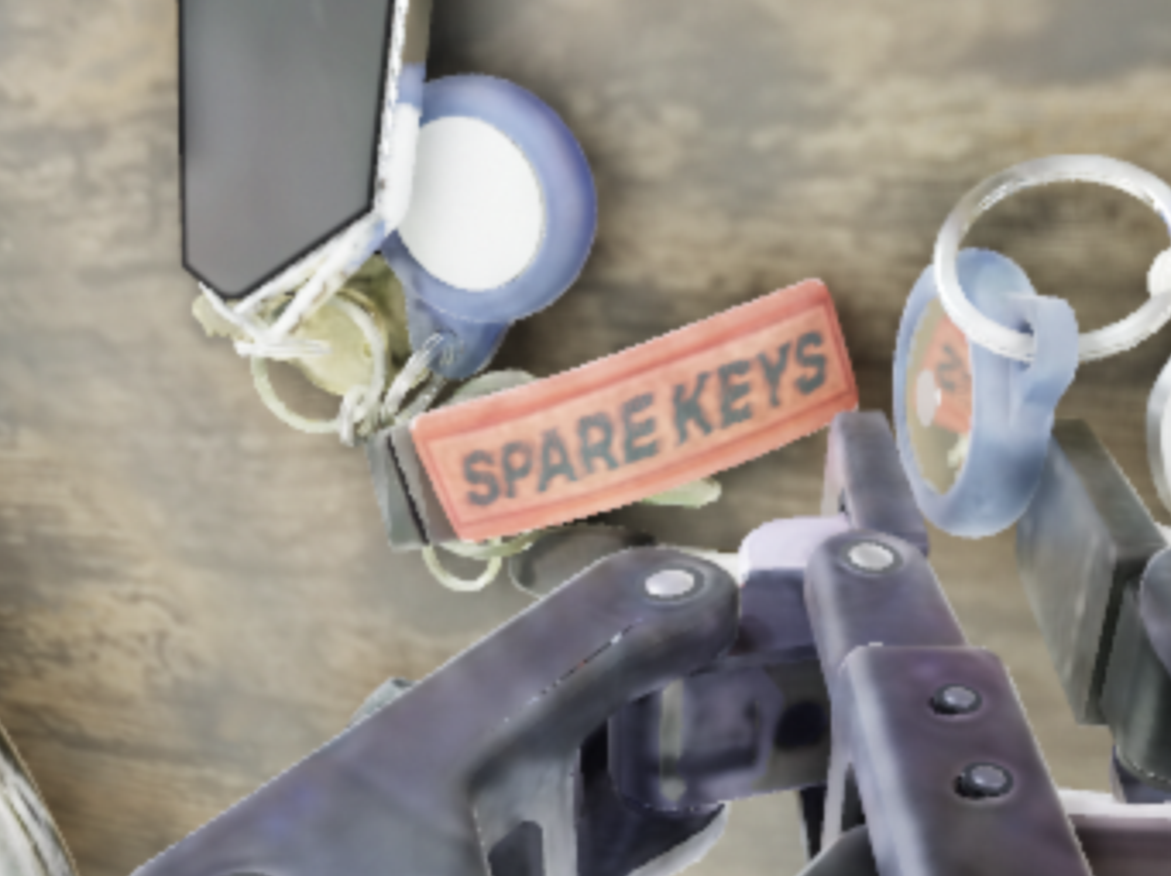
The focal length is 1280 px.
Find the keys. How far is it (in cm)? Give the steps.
Position in the image: (321, 194)
Endpoints: (305, 429), (564, 124)
Apparent span = √((564 - 305)² + (429 - 124)²) = 400 px
Actual span ≈ 6.4 cm
Depth = focal length × actual span / apparent span = 1280 × 6.4 / 400 = 20.5 cm
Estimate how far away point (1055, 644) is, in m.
0.146
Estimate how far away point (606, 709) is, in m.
0.102
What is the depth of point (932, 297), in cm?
17.0
